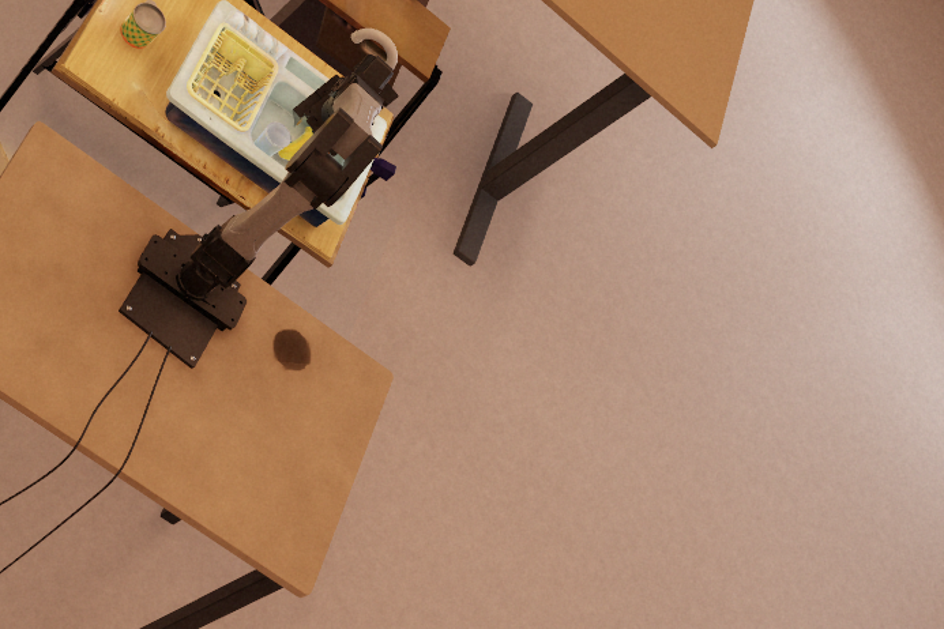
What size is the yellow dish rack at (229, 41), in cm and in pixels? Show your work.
Actual size: about 13.6 cm
Opposite edges: (200, 58), (265, 95)
Size in the image = sqrt((265 - 200)^2 + (95 - 58)^2) = 75 px
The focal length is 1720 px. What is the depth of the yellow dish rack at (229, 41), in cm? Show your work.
Depth = focal length * actual size / size in the image = 1720 * 13.6 / 75 = 311.9 cm
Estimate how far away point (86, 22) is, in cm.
301.8
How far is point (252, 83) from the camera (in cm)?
310.5
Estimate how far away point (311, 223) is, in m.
3.062
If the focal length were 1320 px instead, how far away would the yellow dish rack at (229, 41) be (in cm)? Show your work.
Depth = focal length * actual size / size in the image = 1320 * 13.6 / 75 = 239.4 cm
